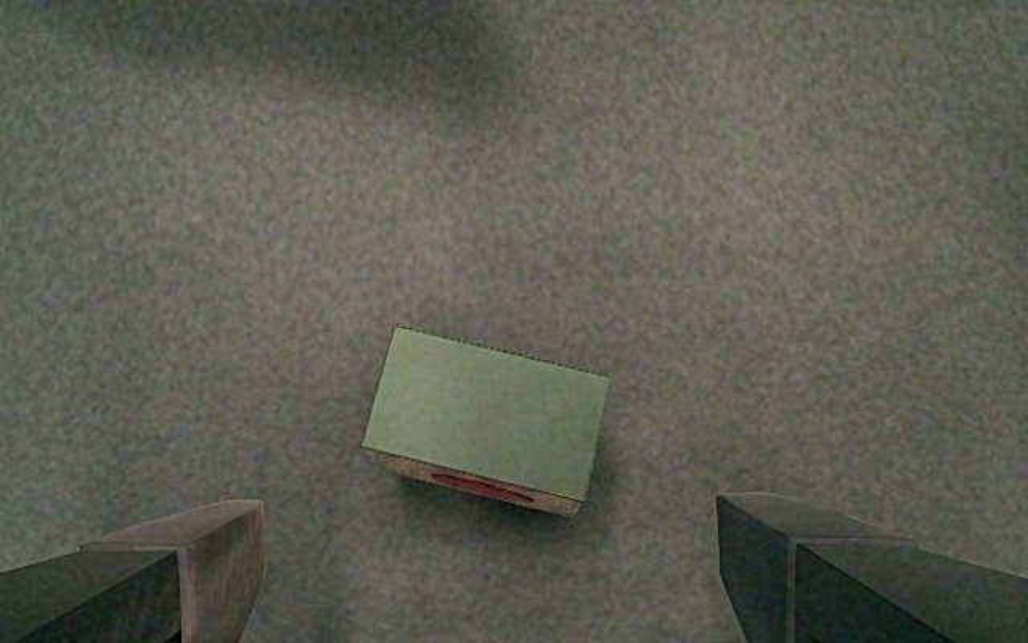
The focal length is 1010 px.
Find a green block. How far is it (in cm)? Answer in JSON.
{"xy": [436, 433], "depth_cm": 15.7}
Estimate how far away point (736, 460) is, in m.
0.193
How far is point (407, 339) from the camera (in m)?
0.161
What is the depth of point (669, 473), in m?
0.192
